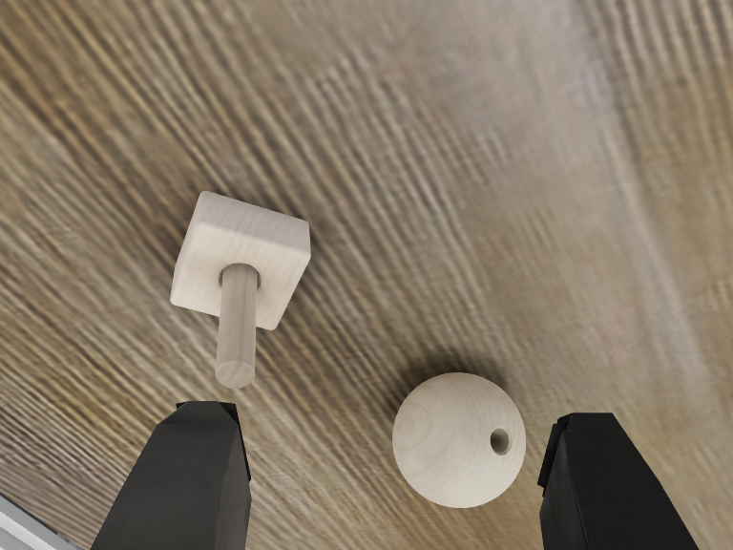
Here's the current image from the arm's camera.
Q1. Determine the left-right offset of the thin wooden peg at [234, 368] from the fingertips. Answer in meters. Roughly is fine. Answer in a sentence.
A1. The off-center distance of the thin wooden peg at [234, 368] from the gripper centerline is 0.03 metres left.

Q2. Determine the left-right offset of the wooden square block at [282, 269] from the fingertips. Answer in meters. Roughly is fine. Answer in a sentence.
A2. The off-center distance of the wooden square block at [282, 269] from the gripper centerline is 0.03 metres left.

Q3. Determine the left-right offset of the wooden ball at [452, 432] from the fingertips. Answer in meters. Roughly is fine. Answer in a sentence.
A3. The off-center distance of the wooden ball at [452, 432] from the gripper centerline is 0.02 metres right.

